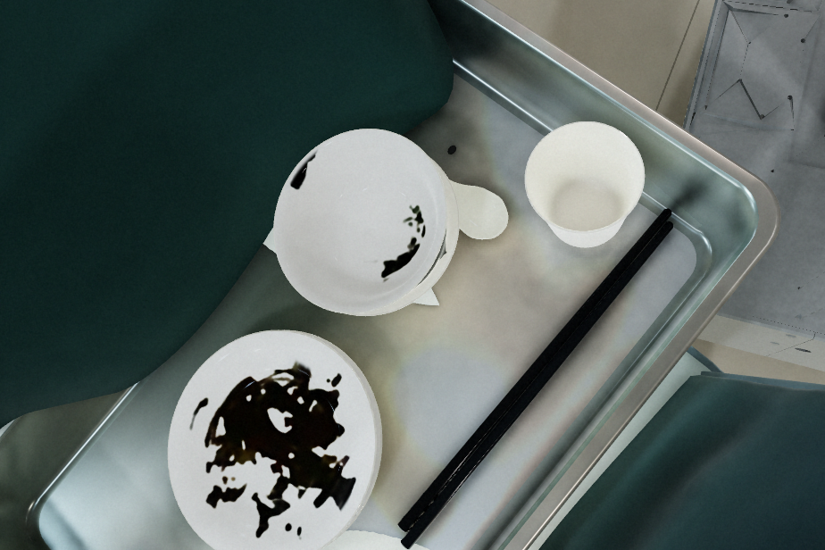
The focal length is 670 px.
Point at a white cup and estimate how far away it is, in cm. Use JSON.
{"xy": [580, 186], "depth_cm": 45.0}
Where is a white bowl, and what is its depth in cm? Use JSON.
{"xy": [341, 254], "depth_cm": 45.4}
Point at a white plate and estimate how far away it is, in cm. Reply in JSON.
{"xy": [287, 421], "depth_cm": 43.9}
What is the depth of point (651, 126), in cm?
39.3
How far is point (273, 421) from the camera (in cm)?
44.1
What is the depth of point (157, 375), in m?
0.489
